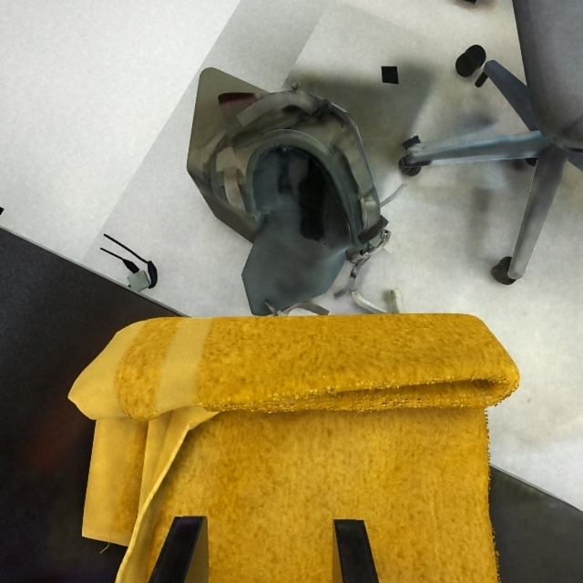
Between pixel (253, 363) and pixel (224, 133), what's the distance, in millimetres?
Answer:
About 653 mm apart.
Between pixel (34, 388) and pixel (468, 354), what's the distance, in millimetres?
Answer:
About 206 mm apart.
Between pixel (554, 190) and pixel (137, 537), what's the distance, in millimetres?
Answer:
About 973 mm apart.
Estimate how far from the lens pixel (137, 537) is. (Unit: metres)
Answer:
Pixel (137, 537) sits about 0.129 m away.
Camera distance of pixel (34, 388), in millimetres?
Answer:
Looks like 166 mm.
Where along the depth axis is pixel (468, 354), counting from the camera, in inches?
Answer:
Close to 4.9 in.
